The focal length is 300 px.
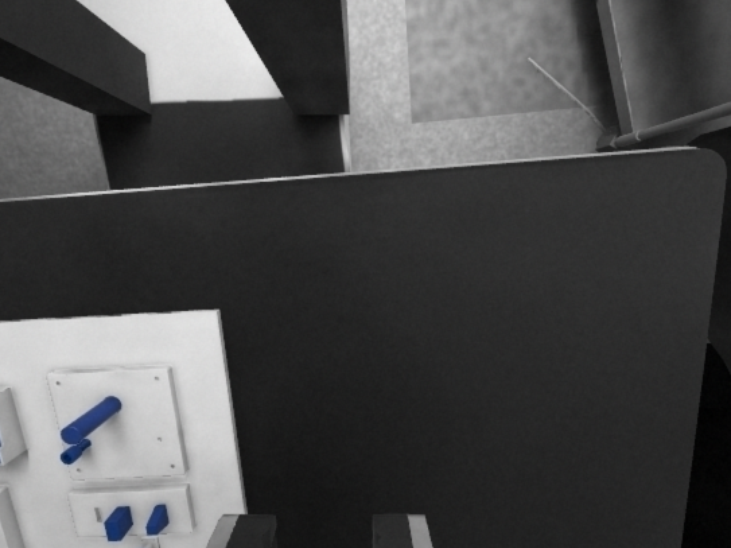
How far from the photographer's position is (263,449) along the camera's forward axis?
300mm

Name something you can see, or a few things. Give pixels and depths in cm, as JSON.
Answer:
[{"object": "blue peg", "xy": [74, 430], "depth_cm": 23.1}]

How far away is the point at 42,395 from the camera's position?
0.277 meters

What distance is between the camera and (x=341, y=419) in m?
0.296

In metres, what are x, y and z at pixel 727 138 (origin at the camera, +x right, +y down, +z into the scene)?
(0.870, -0.330, 0.759)

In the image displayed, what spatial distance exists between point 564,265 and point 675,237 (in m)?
0.097

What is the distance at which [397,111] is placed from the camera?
1040 mm

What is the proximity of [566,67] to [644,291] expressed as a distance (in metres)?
1.113

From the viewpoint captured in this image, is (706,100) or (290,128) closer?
(290,128)

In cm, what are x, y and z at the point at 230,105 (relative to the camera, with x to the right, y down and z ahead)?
(-34.2, -42.5, 74.9)

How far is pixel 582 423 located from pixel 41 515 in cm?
54.9

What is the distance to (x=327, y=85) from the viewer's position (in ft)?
1.948

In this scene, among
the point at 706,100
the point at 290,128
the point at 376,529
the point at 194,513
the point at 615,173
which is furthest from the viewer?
the point at 706,100

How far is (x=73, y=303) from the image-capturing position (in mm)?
269

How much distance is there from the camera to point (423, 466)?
30.8 cm

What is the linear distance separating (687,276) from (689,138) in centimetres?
125.3

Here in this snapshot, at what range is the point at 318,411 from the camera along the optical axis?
0.294 metres

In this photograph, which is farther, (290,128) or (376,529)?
(290,128)
